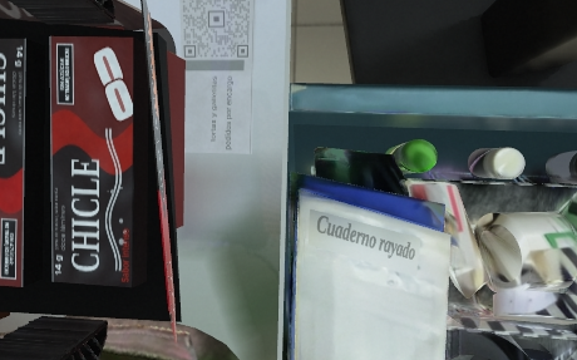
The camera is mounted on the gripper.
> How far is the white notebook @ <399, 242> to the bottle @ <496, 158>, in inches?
3.5 inches
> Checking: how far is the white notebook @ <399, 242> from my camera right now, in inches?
12.1 inches
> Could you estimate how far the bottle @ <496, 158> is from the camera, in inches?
12.7 inches
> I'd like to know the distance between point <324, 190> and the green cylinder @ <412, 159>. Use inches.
2.5 inches
